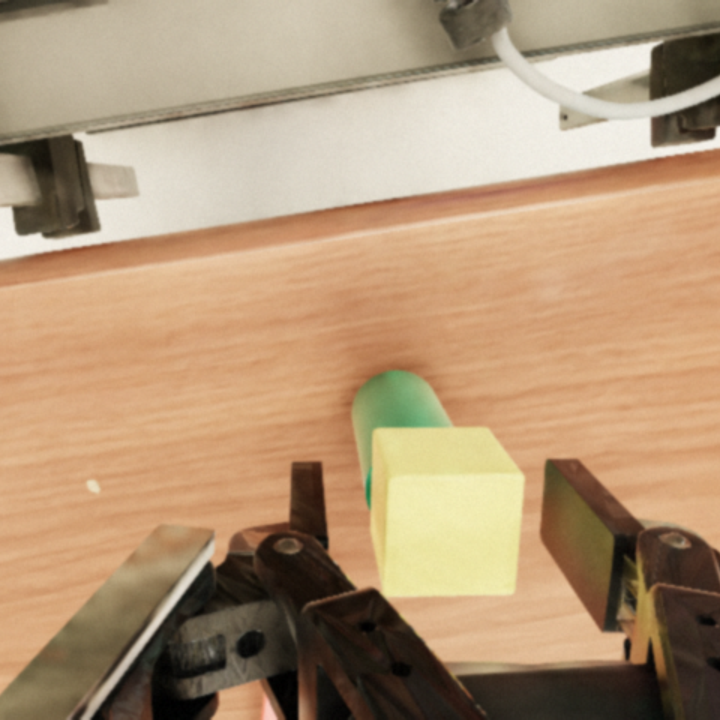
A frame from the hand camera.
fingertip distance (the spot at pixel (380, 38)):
5 in
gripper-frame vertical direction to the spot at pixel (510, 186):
up
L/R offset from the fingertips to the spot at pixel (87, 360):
left: 4 in
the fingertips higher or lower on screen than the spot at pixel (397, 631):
higher
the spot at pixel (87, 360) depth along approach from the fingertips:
3 in
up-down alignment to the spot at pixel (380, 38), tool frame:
up: 5 in
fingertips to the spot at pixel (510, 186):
4 in
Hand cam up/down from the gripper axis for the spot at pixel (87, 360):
up
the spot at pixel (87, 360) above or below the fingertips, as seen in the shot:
above
